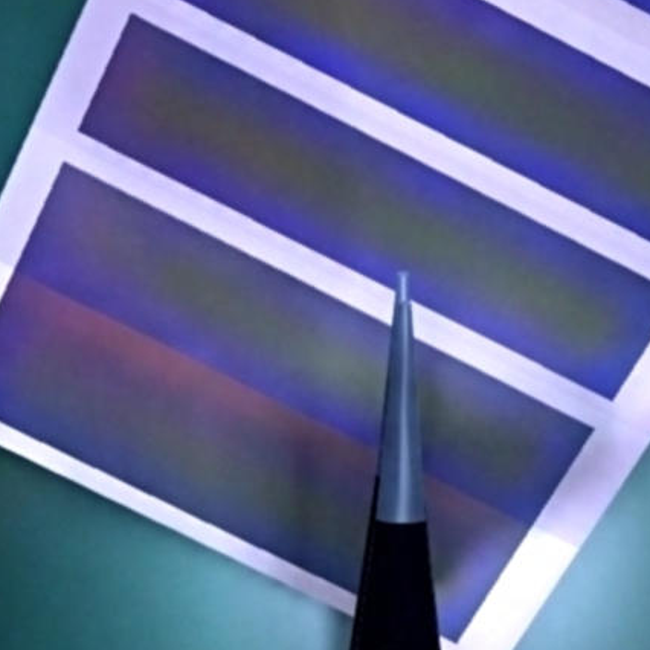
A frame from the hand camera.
**Which one's nearer, pixel (624, 93) or pixel (400, 273)?**
pixel (400, 273)

**What is the depth value of pixel (185, 64)? Measure in cm. Leave out the unit.**
11.4

**Distance of pixel (77, 417) from the lens? Measure in cm. Leave out the unit.**
12.7

**What is the Euclidean distance between pixel (400, 273) and pixel (399, 255)? Measure in cm. Leave out the unit.**
3.5

**Range to pixel (399, 255)? Measure in cm. Leave out the unit.**
11.9

**Tell me the distance from the camera to pixel (377, 417). Measure in cm. Leave out the unit.**
12.5

**how far between pixel (624, 93) and pixel (77, 417)
Measure in cm. Leave out the unit.**
6.4

**So how far away from us is pixel (173, 530) in this picture? Measure in cm. Leave out the unit.**
13.3

